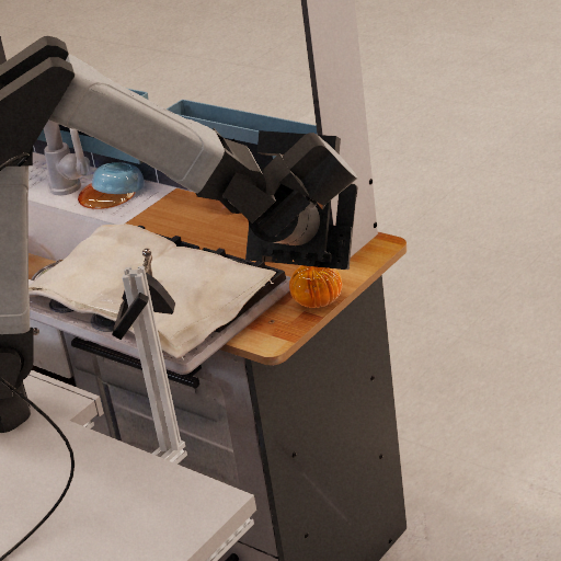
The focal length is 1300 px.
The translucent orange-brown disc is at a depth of 6.3 ft.
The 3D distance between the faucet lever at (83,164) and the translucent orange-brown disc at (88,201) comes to 0.2 ft.
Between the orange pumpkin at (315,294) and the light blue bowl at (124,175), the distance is 1.5 ft.
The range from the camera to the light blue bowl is 6.3 ft.
